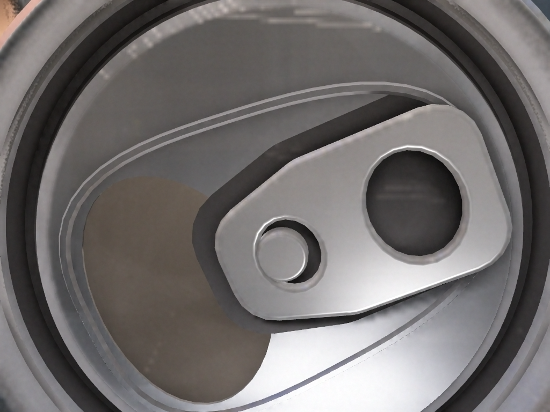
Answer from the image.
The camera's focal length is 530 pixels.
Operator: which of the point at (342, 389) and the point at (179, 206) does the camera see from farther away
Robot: The point at (179, 206).
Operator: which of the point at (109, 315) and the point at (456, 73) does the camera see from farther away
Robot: The point at (109, 315).
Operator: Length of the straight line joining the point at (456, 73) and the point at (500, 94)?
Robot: 0.005 m.
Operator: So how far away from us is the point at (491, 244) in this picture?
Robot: 0.040 m.
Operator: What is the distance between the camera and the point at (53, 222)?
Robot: 0.043 m.
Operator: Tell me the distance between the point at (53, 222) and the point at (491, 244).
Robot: 0.034 m.
